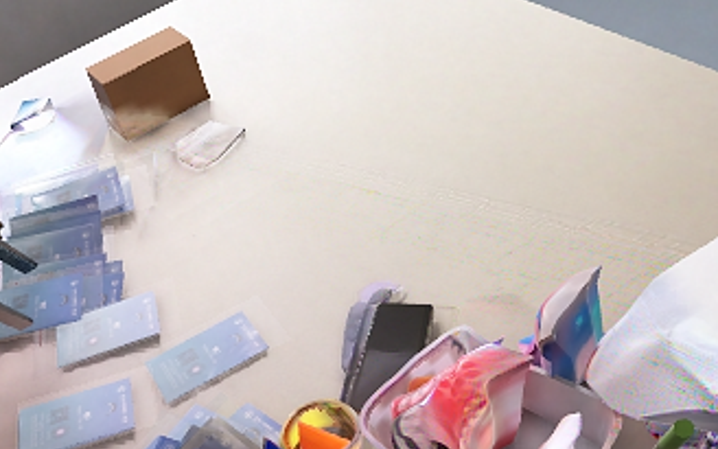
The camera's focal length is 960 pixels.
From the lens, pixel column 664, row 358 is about 82 cm away.
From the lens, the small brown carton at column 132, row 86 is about 152 cm away.
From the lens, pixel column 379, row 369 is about 106 cm away.
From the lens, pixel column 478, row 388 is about 89 cm away.
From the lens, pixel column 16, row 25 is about 299 cm away.
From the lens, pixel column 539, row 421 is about 98 cm away.
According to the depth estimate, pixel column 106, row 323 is 122 cm from the camera.
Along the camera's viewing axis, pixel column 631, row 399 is 82 cm out.
